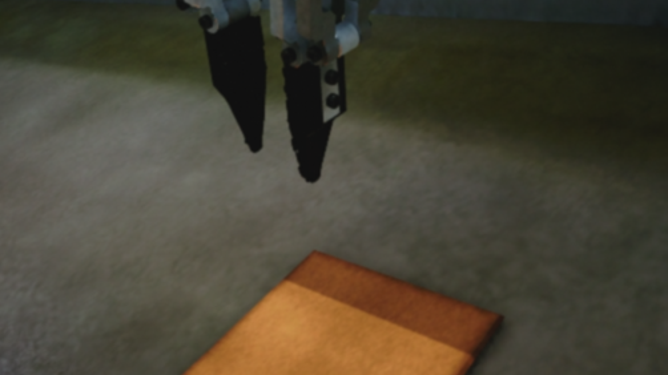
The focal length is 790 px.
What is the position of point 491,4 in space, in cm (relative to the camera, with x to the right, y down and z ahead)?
(11.2, -13.0, 56.2)

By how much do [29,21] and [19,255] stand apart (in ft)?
2.08

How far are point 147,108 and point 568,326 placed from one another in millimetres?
437

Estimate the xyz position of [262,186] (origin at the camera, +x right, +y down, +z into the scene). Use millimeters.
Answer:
(-44, 0, 485)

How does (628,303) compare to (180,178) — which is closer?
(628,303)

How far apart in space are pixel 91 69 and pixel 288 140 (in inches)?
13.91

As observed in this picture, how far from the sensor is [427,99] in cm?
50.8

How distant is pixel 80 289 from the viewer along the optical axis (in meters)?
0.46

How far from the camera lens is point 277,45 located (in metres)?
0.67

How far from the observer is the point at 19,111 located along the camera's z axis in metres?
0.76

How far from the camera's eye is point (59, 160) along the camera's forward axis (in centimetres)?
62.6

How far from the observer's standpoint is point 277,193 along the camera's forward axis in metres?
0.47

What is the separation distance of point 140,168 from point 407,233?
24.4cm

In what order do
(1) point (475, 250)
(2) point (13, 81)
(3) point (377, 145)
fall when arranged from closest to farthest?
(1) point (475, 250) < (3) point (377, 145) < (2) point (13, 81)

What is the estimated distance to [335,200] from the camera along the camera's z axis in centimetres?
44.6

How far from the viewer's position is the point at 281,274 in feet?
1.33

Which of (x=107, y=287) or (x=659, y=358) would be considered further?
(x=107, y=287)

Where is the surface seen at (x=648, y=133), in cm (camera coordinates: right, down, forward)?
(15.9, -2.7, 40.3)

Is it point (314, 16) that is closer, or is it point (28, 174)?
point (314, 16)

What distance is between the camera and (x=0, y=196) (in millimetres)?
606

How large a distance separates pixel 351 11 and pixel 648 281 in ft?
0.54

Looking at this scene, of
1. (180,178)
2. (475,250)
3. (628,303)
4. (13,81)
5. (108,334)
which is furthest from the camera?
(13,81)

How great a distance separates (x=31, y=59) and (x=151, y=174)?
0.43 meters
